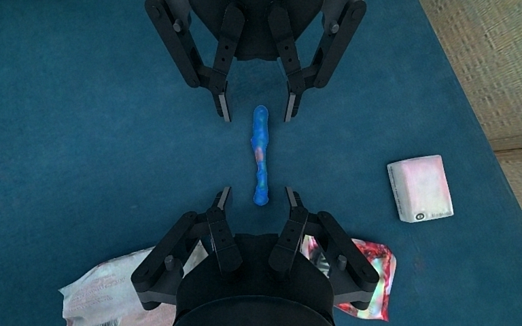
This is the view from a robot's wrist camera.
Operator: Depth to the surface at (126, 208), please. [metres] A rough figure will do.
Robot: 0.22
Operator: Given the wrist camera frame, should the end effector be moved up or down to point directly at the surface at (256, 77)?
Robot: up
Operator: How far must I push the gripper forward so the fingertips line up with the surface at (62, 119)? [metres] A rough figure will do.
Robot: 0.08
Operator: How far is the surface at (126, 208) laterally from where the fingertips are? [metres] A rough figure will do.
Robot: 0.17 to the left
